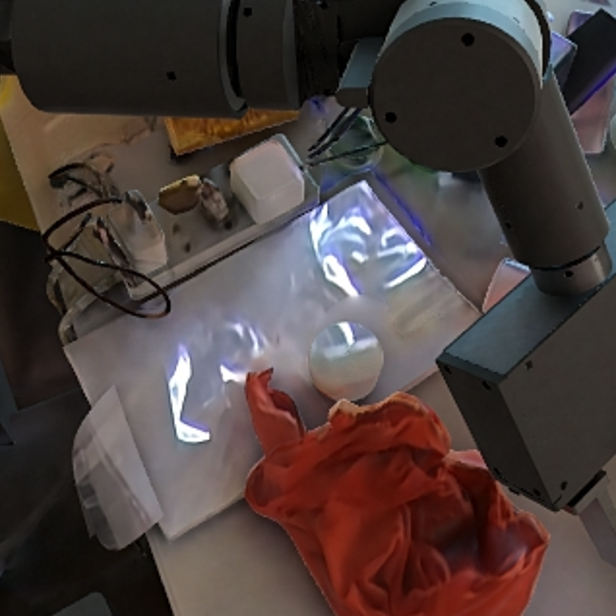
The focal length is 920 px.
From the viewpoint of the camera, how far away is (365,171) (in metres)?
0.71

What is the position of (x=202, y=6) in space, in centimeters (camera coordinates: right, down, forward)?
(-4.2, -11.9, 35.4)

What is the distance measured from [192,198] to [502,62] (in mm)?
351

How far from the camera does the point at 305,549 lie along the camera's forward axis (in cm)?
56.7

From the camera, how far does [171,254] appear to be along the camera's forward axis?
2.120 ft

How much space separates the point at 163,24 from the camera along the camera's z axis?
0.36 meters

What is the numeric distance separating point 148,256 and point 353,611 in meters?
0.26

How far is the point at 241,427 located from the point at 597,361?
0.24 m

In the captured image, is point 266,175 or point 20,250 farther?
point 20,250

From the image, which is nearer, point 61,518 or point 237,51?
point 237,51

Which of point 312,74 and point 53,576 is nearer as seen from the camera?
point 312,74

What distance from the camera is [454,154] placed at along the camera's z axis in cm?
33.6

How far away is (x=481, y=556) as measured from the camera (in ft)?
1.76

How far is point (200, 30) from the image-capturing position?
0.35 m

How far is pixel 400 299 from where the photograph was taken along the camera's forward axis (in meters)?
0.65

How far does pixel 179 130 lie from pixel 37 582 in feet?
2.75

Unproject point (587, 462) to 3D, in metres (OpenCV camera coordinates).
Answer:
(0.134, 0.073, 0.463)
